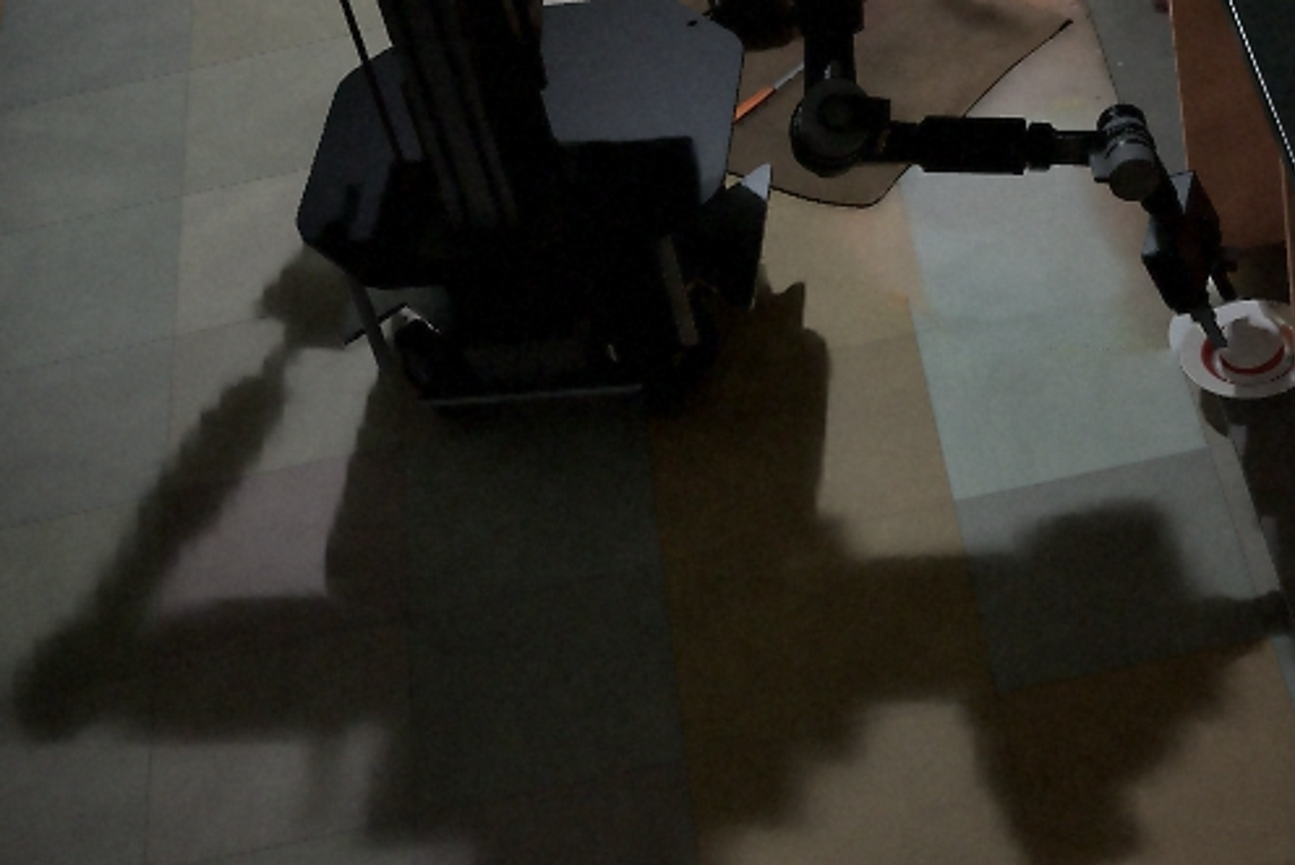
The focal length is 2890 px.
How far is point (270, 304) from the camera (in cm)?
386.5
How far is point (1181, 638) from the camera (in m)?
3.180
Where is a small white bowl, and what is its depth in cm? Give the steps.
Location: (1264, 359)
Edges: (1251, 316), (1251, 380)
Size in pixels = 380 - 316 = 64 px
Physical size ~ 7.6 cm
Depth = focal length * physical size / size in pixels = 2890 * 7.6 / 64 = 343.2 cm
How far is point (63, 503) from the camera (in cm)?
365.3
